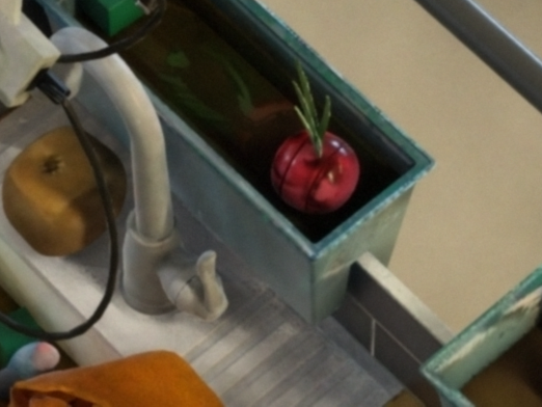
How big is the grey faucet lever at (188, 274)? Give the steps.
Real size ~ 4.9 cm
Opposite edges: (181, 245), (199, 318)
Size in pixels = sqrt((199 - 181)**2 + (318 - 245)**2) = 75 px
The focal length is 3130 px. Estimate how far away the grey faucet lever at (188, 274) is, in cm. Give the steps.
Depth = focal length * real size / size in pixels = 3130 * 4.9 / 75 = 204.5 cm
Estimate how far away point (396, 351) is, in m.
1.923
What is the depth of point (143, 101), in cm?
182.8
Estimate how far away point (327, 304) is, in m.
1.906
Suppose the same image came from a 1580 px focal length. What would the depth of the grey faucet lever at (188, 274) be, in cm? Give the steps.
Depth = focal length * real size / size in pixels = 1580 * 4.9 / 75 = 103.2 cm
